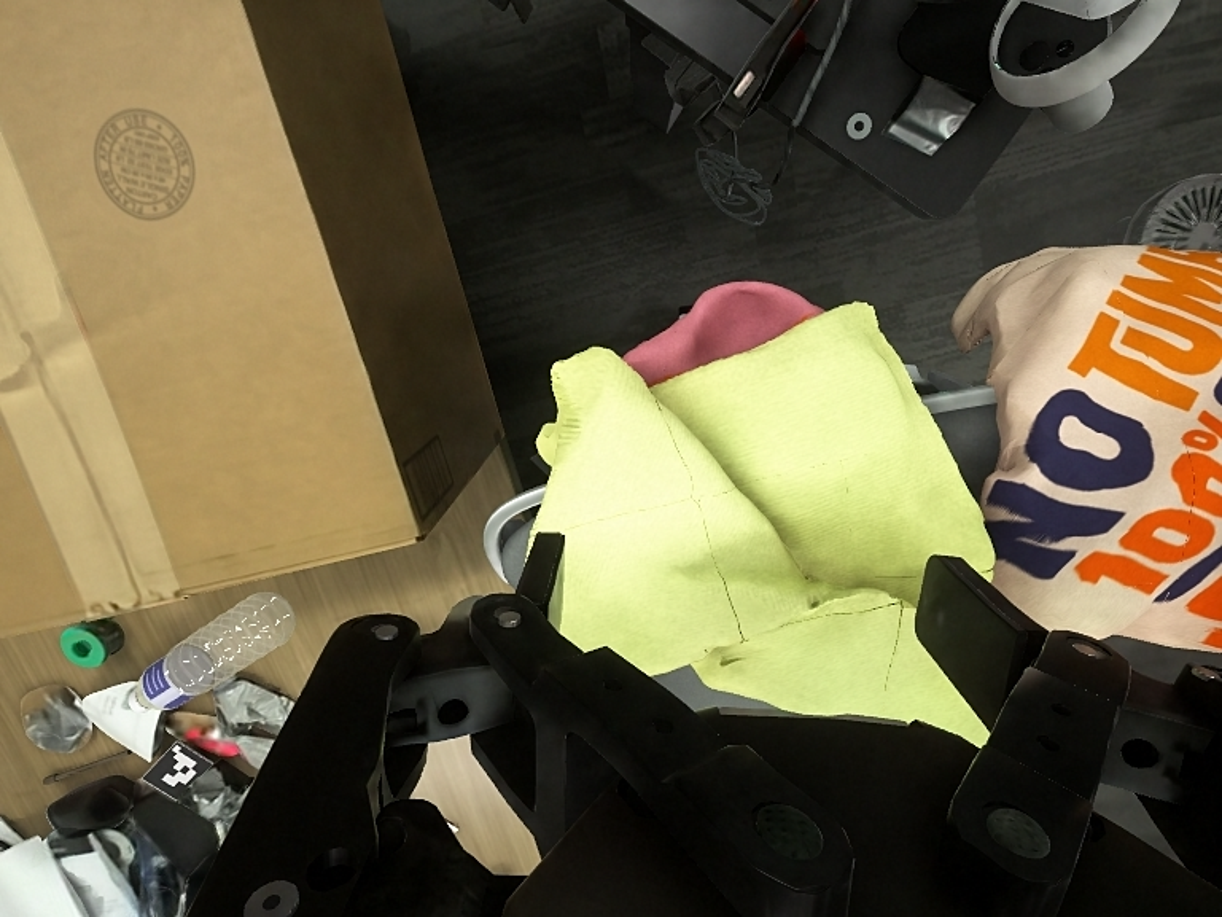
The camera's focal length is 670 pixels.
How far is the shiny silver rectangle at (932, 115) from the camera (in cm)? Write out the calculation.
Physical size ≈ 4.5 cm
Edges: (907, 97), (954, 131)
Size in the image = √((954 − 907)² + (131 − 97)²) = 58 px
Depth = focal length × physical size / size in the image = 670 × 4.5 / 58 = 52.0 cm
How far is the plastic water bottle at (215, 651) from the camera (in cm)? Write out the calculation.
Physical size ≈ 17.9 cm
Edges: (138, 700), (290, 605)
Size in the image = √((290 − 138)² + (700 − 605)²) = 179 px
Depth = focal length × physical size / size in the image = 670 × 17.9 / 179 = 67.0 cm
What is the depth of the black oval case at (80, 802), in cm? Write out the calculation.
Physical size ≈ 9.0 cm
Edges: (52, 802), (132, 802)
Size in the image = 132 − 52 = 80 px
Depth = focal length × physical size / size in the image = 670 × 9.0 / 80 = 75.4 cm
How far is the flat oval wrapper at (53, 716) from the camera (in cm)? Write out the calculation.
Physical size ≈ 8.3 cm
Edges: (40, 688), (70, 752)
Size in the image = √((70 − 40)² + (752 − 688)²) = 71 px
Depth = focal length × physical size / size in the image = 670 × 8.3 / 71 = 78.3 cm
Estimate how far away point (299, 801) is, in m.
0.08
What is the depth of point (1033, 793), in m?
0.08
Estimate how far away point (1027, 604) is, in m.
0.28
